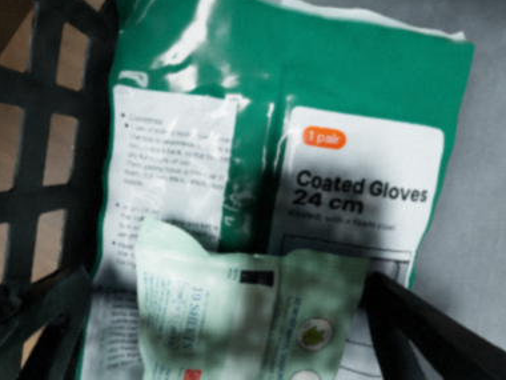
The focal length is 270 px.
where's the point at [406, 224] from the tool tip, lateral vertical and depth
(in inches) Right 2.6 in, up 0.8 in and forward 0.4 in
where's the point at [316, 139] from the tool tip, lateral vertical and depth
(in inches) Right 1.2 in, up 2.0 in and forward 0.7 in
where's the point at [56, 62] from the tool tip, lateral vertical and depth
(in inches) Left 2.2 in, up 3.0 in and forward 0.8 in
